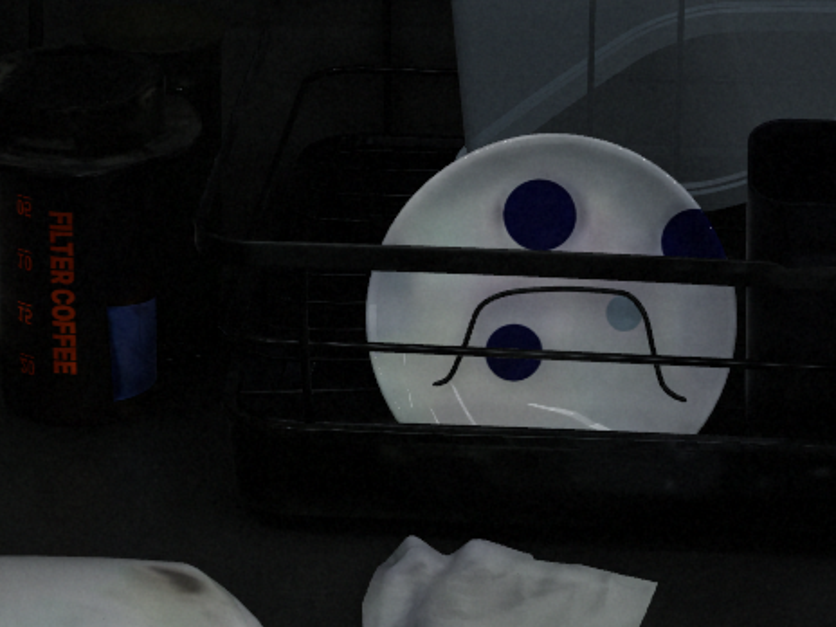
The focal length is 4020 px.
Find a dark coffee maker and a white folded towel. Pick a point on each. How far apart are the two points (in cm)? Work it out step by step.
Dark coffee maker: at (42, 145), depth ≈ 154.7 cm
White folded towel: at (447, 626), depth ≈ 142.9 cm
Difference across the image ≈ 23.4 cm
Depth difference = 154.7 - 142.9 = 11.8 cm
Distance = √(difference across the image² + depth difference²) = √(23.4² + 11.8²) = 26.2 cm
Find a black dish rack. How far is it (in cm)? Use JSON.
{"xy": [290, 355], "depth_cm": 163.0}
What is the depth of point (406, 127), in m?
1.768
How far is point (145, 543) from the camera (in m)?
1.514
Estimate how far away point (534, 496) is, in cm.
150.0
